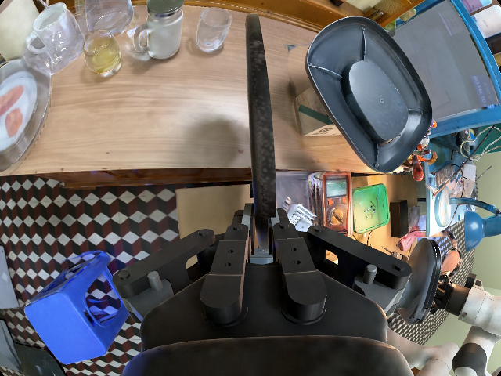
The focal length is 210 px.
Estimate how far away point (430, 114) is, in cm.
34.0
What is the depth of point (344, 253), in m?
0.087
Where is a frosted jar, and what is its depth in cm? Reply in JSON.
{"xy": [167, 40], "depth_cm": 31.8}
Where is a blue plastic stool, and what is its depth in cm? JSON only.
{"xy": [89, 338], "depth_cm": 43.7}
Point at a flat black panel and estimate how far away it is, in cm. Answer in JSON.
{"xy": [255, 100], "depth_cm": 11.4}
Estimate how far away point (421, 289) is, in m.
0.263
